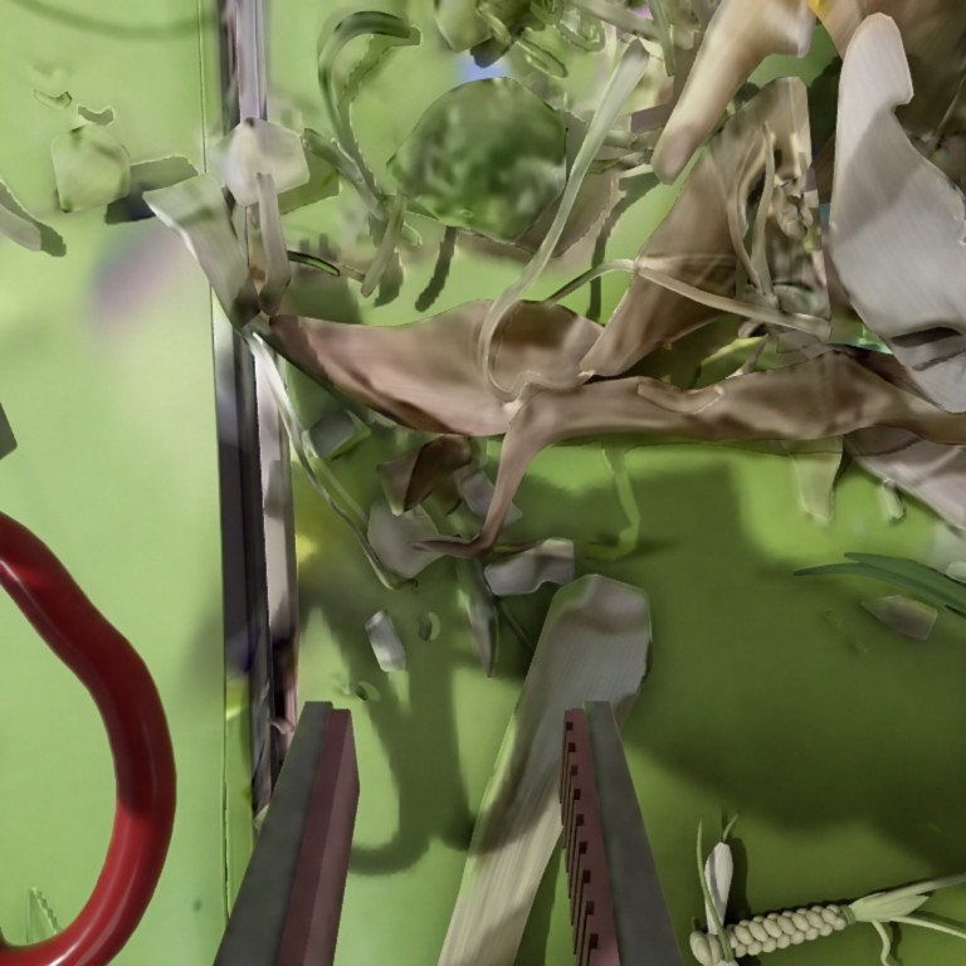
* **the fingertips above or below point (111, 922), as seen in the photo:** above
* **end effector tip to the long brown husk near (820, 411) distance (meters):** 0.169
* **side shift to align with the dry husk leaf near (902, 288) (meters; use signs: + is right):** 0.139
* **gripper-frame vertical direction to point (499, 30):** up
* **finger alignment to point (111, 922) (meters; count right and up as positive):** (-0.071, -0.057)
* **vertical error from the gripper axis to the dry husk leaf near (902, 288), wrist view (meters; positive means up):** 0.021
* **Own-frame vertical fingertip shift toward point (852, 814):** down
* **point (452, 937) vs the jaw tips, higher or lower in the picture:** lower
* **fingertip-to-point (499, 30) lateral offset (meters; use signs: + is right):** 0.010
